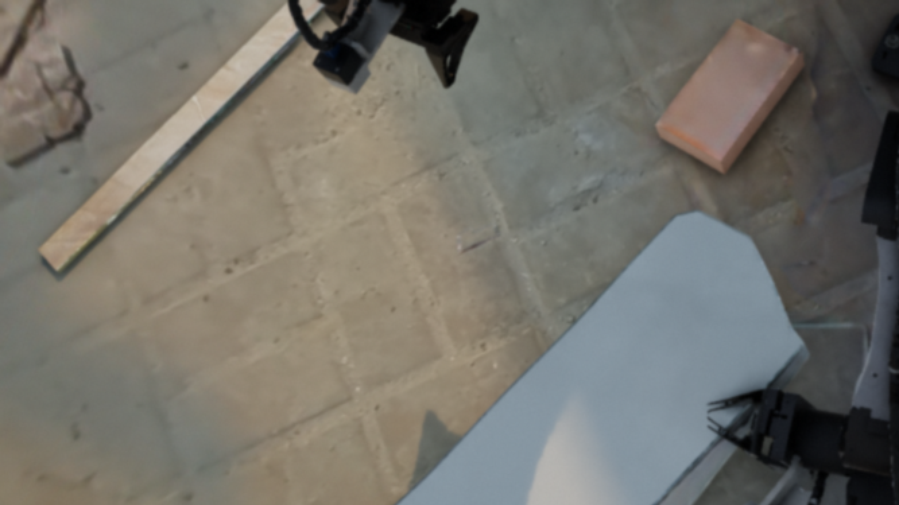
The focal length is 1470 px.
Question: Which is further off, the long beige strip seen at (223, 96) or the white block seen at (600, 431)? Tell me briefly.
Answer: That would be the long beige strip.

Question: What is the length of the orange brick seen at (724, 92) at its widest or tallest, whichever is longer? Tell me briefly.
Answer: Roughly 0.15 metres.

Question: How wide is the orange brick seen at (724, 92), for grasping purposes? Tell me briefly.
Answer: Looks like 0.09 metres.

